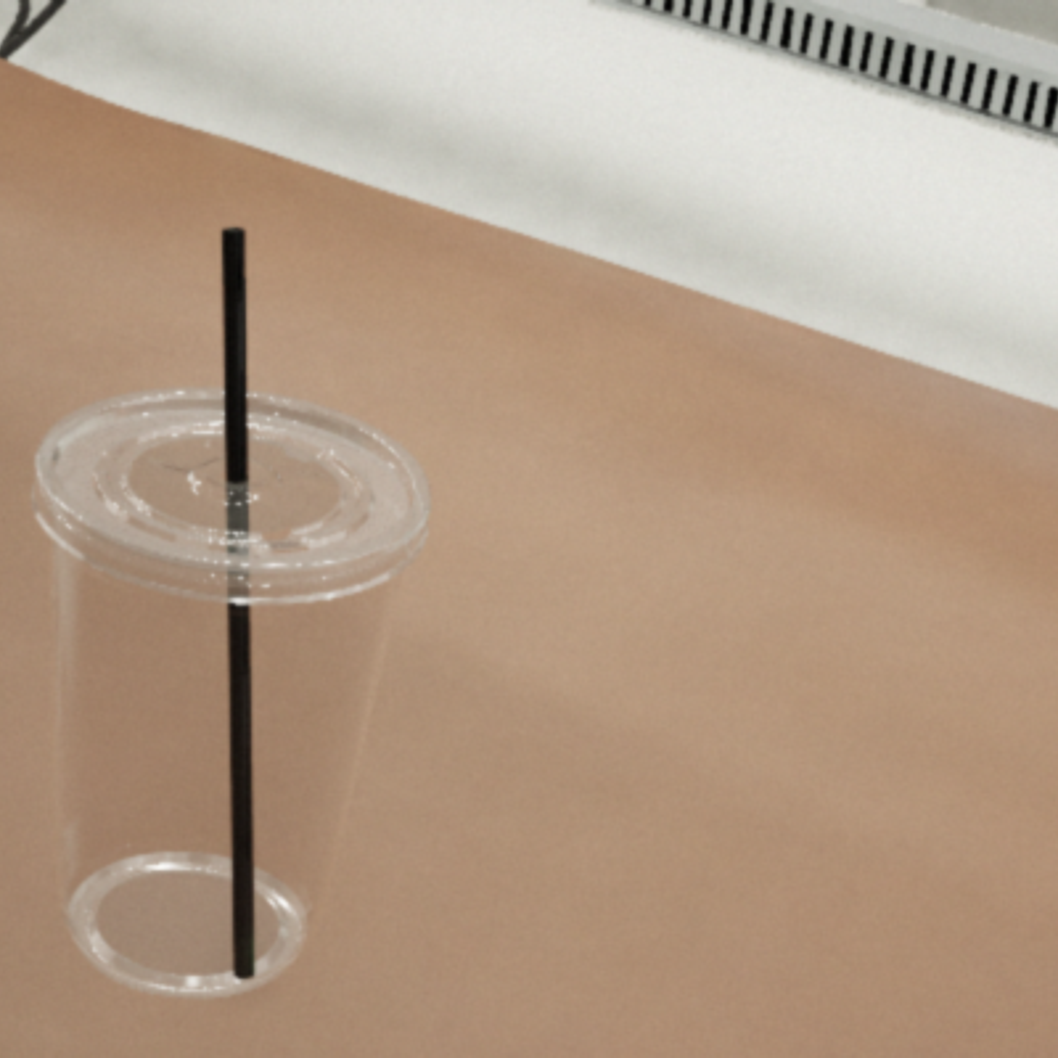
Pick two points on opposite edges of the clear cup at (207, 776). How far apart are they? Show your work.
Actual size ≈ 7.8 cm
Opposite edges: (53, 760), (351, 791)
Apparent size = sqrt((351 - 53)^2 + (791 - 760)^2) = 300 px
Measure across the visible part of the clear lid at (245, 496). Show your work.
Actual size ≈ 9.8 cm
Opposite edges: (34, 475), (427, 515)
Apparent size = sqrt((427 - 34)^2 + (515 - 475)^2) = 395 px
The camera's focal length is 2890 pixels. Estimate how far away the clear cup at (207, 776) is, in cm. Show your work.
Distance from the camera = focal length * actual size / apparent size = 2890 * 7.8 / 300 = 75.1 cm
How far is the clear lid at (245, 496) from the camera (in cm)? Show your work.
Distance from the camera = focal length * actual size / apparent size = 2890 * 9.8 / 395 = 71.7 cm
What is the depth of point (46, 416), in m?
1.074
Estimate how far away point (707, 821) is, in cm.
89.9
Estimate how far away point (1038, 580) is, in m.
1.082
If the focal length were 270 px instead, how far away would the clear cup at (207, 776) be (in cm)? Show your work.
Distance from the camera = focal length * actual size / apparent size = 270 * 7.8 / 300 = 7.0 cm
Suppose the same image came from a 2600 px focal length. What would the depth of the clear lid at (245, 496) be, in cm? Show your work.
Distance from the camera = focal length * actual size / apparent size = 2600 * 9.8 / 395 = 64.5 cm
